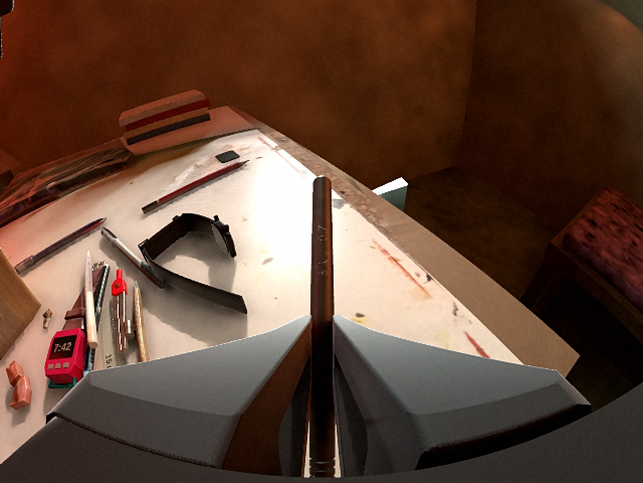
**Question:** Compute the depth of the book seen at (x=177, y=101) in camera coordinates. Don't use digits.
**Answer:** five hundred fifty-four millimetres

**Question:** I need to know which of the reddish angular blocks seen at (x=27, y=389) and the spot at pixel (x=80, y=166) is farther from the camera.
**Answer:** the spot at pixel (x=80, y=166)

**Question:** I'd like to know how much farther the black wristwatch seen at (x=153, y=243) is than the pink digital watch seen at (x=70, y=369) from where the camera is. Don't use digits.
**Answer:** one hundred three millimetres

**Question:** Quick check: how far is the spot at pixel (x=312, y=110) from the white pointed stick seen at (x=90, y=321)? Don't use digits.
**Answer:** one thousand three hundred twenty-three millimetres

**Question:** Guess how far the white pointed stick seen at (x=90, y=321) is from the lens. Don't use digits.
**Answer:** one hundred sixty-eight millimetres

**Question:** depth check: the spot at pixel (x=315, y=60) vs the spot at pixel (x=331, y=106), which is farther
**Answer:** the spot at pixel (x=331, y=106)

**Question:** For this image, is the spot at pixel (x=312, y=110) less than 1700 millimetres away from the camera? Reply YES or NO.
**Answer:** YES

**Question:** Can you tell if the spot at pixel (x=562, y=251) is closer to the camera than the spot at pixel (x=315, y=265)? Reply YES or NO.
**Answer:** NO

